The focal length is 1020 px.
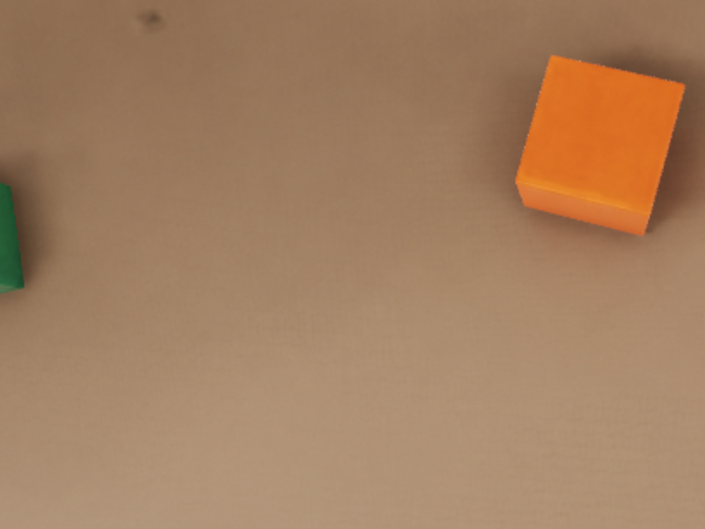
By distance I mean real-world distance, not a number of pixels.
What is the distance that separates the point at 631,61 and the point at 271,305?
0.593 ft

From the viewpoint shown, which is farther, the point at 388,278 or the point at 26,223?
the point at 26,223

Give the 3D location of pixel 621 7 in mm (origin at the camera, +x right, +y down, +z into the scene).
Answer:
(111, -106, 416)

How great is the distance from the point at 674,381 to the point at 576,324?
0.143 feet

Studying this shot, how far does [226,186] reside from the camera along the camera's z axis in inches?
17.56

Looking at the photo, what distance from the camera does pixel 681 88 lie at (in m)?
0.356

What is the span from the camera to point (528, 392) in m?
0.405

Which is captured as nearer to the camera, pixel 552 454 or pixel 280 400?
pixel 552 454

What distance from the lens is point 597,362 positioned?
400 mm

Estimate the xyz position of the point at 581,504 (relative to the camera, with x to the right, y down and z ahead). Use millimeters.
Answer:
(89, 93, 394)

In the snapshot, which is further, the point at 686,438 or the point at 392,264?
the point at 392,264

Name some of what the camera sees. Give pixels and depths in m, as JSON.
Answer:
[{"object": "orange block", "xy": [569, 173], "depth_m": 0.362}]

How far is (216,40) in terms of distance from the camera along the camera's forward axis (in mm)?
456

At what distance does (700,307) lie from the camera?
15.48 inches

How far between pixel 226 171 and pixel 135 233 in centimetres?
4.9

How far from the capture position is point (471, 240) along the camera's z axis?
0.418 metres

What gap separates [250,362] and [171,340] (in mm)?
37

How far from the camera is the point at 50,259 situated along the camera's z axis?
46.1cm
